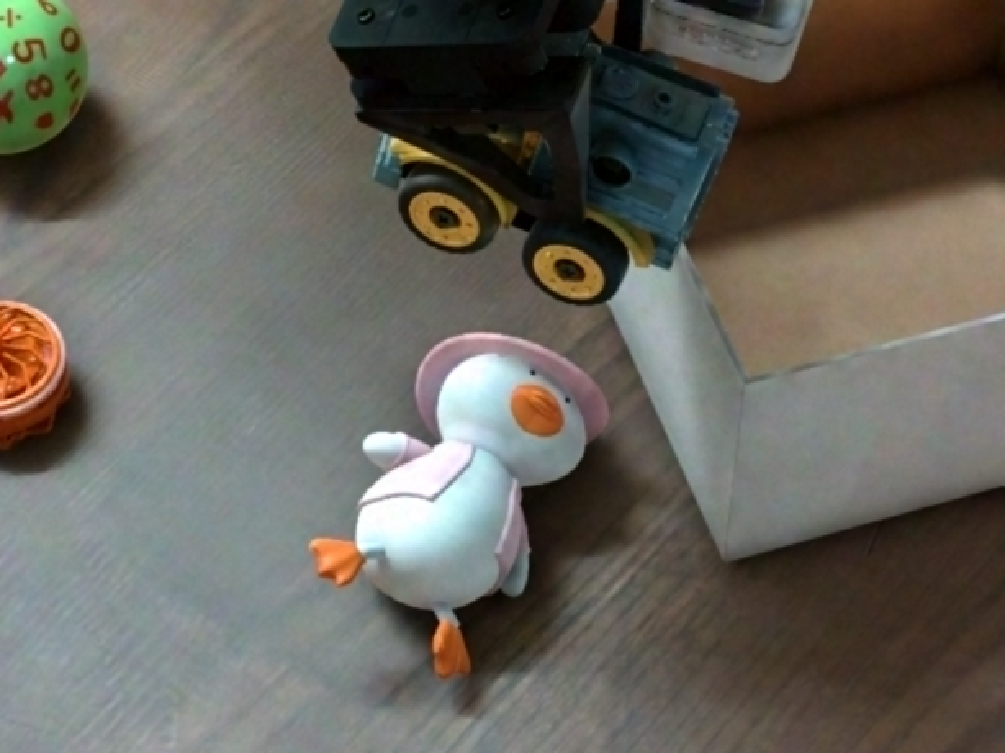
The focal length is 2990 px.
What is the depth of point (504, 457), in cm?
101.0
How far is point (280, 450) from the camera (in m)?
1.06
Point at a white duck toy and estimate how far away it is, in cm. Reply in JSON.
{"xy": [450, 531], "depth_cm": 98.2}
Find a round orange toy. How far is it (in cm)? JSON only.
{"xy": [0, 352], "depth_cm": 104.8}
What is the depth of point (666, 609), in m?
1.02
